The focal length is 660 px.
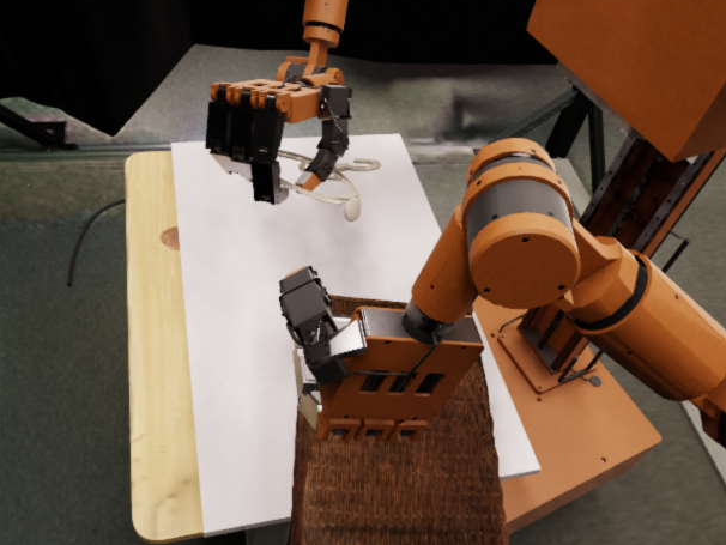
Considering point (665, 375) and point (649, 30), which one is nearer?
point (665, 375)

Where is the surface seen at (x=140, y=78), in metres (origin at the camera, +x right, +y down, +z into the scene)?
(-0.789, -0.689, 2.339)

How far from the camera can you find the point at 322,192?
132.5 centimetres

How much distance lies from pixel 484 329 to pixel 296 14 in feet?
5.54

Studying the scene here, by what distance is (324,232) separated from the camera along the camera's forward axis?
1.25 meters

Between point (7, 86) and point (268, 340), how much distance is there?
70.52 inches

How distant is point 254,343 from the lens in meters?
1.07

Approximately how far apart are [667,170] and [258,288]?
2.379ft

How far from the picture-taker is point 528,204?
39.5cm

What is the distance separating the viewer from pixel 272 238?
1.22m

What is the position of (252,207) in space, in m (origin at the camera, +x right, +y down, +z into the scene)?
(-0.213, -0.124, 1.267)

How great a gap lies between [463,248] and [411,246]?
0.78 meters

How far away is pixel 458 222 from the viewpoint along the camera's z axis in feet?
1.59

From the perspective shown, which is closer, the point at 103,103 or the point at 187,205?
the point at 187,205

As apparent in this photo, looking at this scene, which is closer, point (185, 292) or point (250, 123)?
point (250, 123)

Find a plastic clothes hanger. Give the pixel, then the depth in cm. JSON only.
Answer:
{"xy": [350, 213], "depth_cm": 84.2}

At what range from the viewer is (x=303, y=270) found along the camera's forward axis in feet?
2.12

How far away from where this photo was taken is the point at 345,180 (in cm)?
98.4
